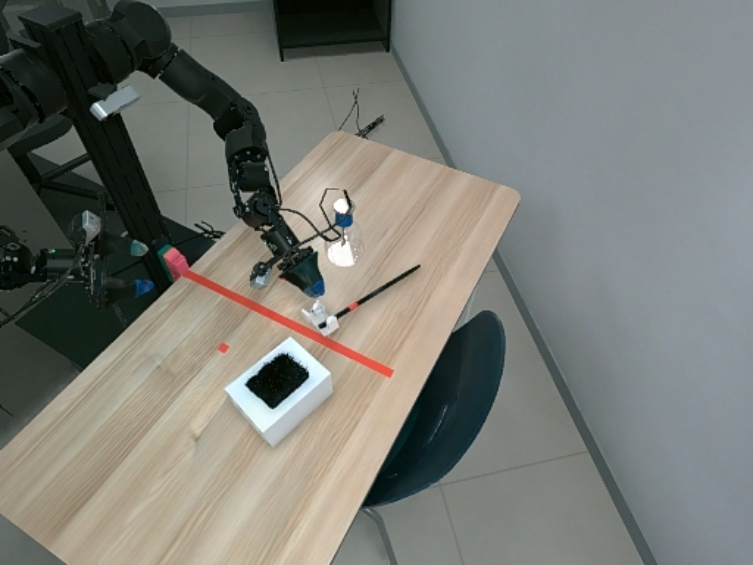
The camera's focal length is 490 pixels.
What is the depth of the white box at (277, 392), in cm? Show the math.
Real size ≈ 15.7 cm
Edges: (247, 419), (315, 359)
Size in pixels = sqrt((315 - 247)^2 + (419 - 359)^2) = 91 px
Distance = focal length * real size / size in pixels = 490 * 15.7 / 91 = 84.5 cm
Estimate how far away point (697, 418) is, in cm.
113.7
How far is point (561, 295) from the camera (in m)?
1.650
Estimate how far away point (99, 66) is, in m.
0.812
